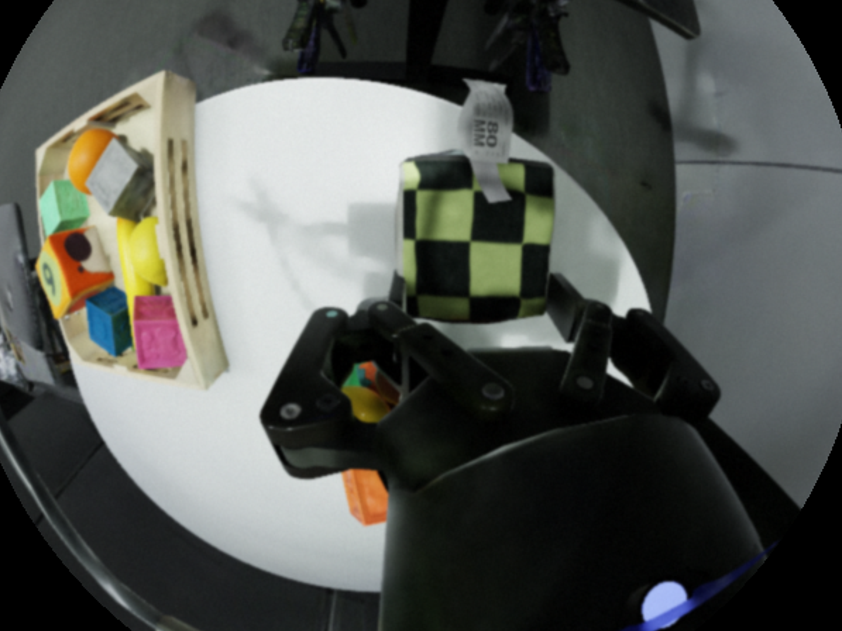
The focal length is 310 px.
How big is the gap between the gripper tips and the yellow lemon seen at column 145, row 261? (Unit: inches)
approx 10.7 in
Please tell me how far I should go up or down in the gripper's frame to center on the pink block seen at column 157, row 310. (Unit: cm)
Shift 5.3 cm down.
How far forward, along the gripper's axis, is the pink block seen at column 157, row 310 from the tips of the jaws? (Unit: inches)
Still 1.2 in.
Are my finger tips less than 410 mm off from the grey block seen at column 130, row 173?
yes
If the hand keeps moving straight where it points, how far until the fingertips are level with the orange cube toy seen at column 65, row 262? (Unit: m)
0.005 m more.
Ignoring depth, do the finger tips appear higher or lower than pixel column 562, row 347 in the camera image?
The finger tips are higher in the camera image.
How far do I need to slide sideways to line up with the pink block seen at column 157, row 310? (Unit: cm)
Around 28.2 cm to the left.
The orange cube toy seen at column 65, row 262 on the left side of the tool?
yes
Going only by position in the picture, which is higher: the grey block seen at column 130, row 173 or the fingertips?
In the picture, the grey block seen at column 130, row 173 appears higher than the fingertips.
